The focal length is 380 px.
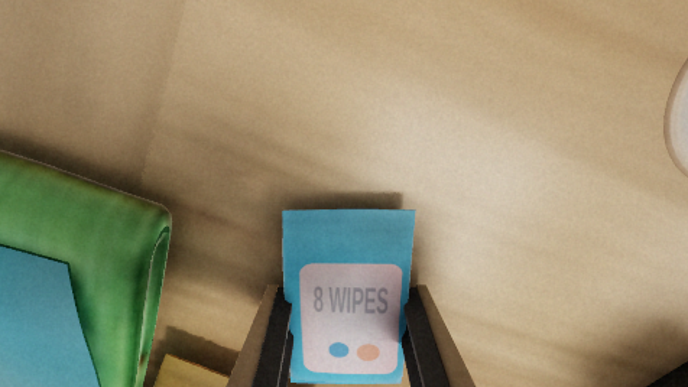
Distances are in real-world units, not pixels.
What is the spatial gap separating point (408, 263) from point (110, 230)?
111 mm

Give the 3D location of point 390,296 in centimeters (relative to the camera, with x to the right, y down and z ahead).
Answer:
(1.9, 4.2, 15.4)

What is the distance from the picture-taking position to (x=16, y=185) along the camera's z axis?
0.435 ft

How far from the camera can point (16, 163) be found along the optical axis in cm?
13.8

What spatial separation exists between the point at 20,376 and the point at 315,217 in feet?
0.45

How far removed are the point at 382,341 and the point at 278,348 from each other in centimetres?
5.0

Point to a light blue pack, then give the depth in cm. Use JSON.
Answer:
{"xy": [351, 253], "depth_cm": 14.7}

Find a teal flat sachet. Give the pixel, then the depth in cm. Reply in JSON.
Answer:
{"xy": [12, 348], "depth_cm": 14.6}

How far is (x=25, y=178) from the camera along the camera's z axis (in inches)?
5.31

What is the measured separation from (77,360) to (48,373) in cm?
1.4

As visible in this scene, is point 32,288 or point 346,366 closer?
point 32,288

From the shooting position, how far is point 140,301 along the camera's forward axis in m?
0.15

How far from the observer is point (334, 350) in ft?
0.54

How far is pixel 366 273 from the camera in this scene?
0.492ft

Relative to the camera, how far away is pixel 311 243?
148 millimetres

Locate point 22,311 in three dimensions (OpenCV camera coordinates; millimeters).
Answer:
(-121, 45, 140)

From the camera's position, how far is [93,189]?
0.14m

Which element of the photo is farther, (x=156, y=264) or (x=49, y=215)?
(x=156, y=264)
